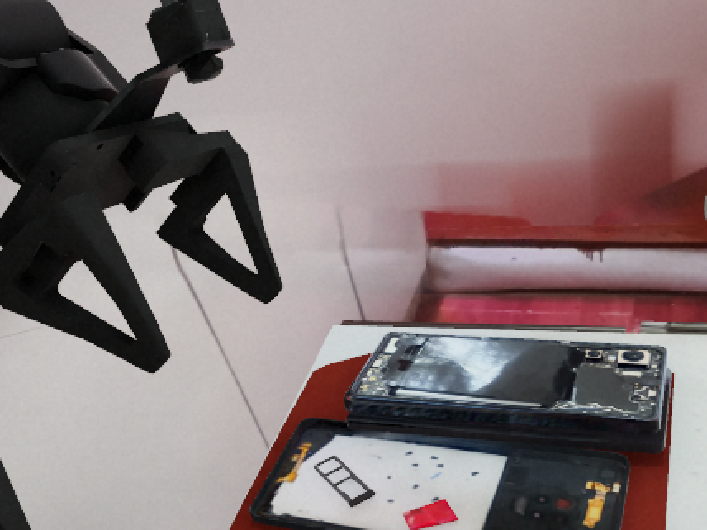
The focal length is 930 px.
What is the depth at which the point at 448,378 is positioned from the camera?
545 mm

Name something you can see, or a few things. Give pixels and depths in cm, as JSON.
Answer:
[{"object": "open phone", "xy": [625, 383], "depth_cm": 51.9}]

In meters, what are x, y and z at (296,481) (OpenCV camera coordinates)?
(-0.032, 0.119, 0.510)

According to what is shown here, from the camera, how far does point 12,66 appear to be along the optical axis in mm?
411

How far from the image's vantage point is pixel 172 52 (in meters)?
0.397

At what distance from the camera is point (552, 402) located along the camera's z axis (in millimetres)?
512

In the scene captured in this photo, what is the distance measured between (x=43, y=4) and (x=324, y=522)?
0.300 metres

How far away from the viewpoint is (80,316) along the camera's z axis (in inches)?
15.64

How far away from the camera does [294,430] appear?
544 millimetres

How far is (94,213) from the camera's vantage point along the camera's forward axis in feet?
1.240

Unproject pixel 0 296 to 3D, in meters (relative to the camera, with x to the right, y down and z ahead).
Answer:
(-0.154, 0.013, 0.393)

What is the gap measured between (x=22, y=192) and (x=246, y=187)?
0.396 feet

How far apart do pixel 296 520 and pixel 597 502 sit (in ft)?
0.487

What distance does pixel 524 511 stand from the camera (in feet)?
1.536
